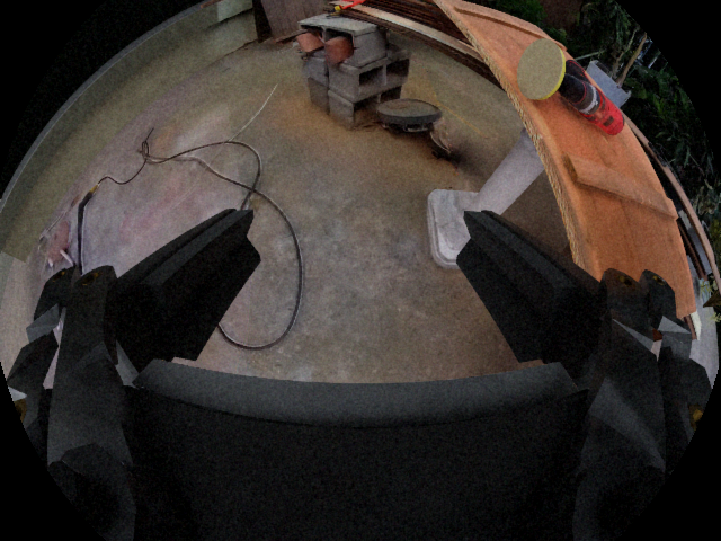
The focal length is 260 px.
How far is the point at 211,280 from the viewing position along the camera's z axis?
0.215ft

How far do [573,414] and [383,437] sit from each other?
20mm

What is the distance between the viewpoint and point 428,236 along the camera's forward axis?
964mm

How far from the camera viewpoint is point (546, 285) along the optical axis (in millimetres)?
43

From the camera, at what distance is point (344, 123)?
1.15 meters

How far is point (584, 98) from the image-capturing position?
197 millimetres

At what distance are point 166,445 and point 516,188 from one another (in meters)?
0.75

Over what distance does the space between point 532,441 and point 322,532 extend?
19 millimetres

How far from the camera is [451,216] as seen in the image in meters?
0.92

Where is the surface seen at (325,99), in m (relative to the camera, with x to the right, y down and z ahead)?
(-0.182, -0.874, 1.101)

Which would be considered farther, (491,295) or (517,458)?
(491,295)

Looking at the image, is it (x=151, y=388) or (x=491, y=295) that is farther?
(x=491, y=295)

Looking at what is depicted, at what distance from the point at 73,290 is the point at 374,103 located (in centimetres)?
135.5

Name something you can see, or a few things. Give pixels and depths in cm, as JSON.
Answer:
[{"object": "grey concrete block", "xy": [350, 114], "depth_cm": 104.6}, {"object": "red cordless drill", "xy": [570, 79], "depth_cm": 18.8}, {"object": "grey round disc", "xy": [395, 108], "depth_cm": 97.5}]

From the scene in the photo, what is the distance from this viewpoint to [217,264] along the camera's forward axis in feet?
0.23

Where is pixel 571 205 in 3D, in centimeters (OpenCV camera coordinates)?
(20.9, -6.4, 18.7)

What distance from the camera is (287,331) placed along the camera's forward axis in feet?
2.78

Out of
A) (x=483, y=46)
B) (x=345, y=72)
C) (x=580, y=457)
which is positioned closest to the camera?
(x=580, y=457)
